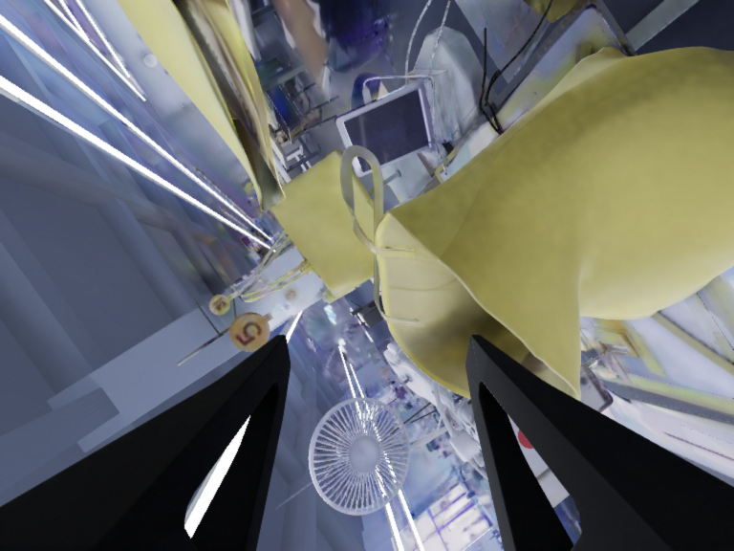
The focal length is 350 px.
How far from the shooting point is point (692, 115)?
217 millimetres

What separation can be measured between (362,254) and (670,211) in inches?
34.20

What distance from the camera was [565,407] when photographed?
2.71 inches

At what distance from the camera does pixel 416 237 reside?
0.22 m

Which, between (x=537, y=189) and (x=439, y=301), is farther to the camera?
(x=439, y=301)

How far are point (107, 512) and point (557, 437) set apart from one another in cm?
6.9

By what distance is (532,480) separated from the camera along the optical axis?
9.0 centimetres

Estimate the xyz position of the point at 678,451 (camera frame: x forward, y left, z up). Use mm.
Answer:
(573, -507, -286)

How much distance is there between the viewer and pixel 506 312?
219mm

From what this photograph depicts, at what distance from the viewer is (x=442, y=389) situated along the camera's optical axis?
678 millimetres

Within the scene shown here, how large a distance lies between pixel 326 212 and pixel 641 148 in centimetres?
94.1

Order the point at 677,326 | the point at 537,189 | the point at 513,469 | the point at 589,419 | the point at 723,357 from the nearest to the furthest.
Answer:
1. the point at 589,419
2. the point at 513,469
3. the point at 537,189
4. the point at 723,357
5. the point at 677,326

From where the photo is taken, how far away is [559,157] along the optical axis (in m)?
0.21

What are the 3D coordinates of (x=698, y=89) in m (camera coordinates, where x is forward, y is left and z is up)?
(0.216, -0.203, 0.114)

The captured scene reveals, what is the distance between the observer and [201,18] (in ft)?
0.77

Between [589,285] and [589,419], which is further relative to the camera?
[589,285]

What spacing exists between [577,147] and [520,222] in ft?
0.18
